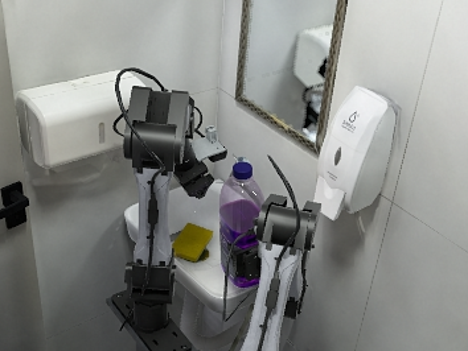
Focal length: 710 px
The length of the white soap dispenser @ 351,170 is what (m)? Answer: approximately 0.20m
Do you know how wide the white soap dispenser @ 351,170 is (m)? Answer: approximately 0.13m
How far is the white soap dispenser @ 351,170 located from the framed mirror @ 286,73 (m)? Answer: approximately 0.33m
